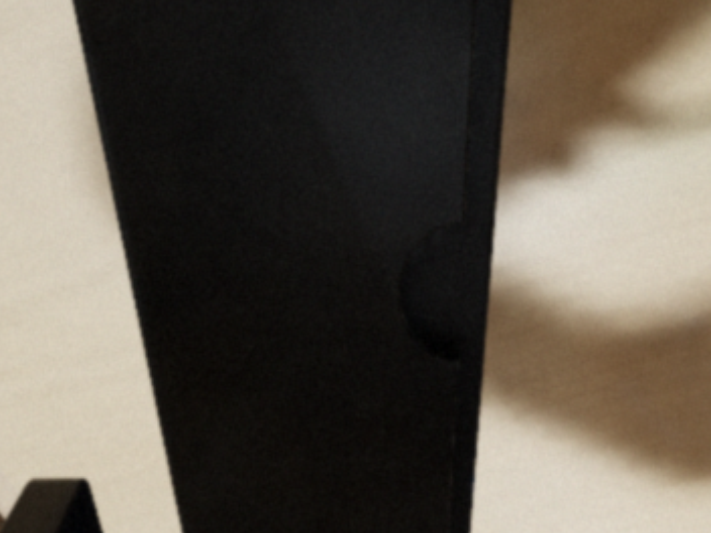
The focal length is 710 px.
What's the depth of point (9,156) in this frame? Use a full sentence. Point (9,156) lies at roughly 24.6 cm from the camera.
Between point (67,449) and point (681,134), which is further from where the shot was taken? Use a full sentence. Between point (681,134) and point (67,449), the one lying at greater depth is point (67,449).
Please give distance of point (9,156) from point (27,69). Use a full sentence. Measured point to point, point (9,156) and point (27,69) are 3.2 cm apart.
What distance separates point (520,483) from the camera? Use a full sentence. The depth at point (520,483) is 32.0 cm.
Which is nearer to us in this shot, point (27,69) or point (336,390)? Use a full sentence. Point (27,69) and point (336,390) differ in depth, and the closer of them is point (336,390).
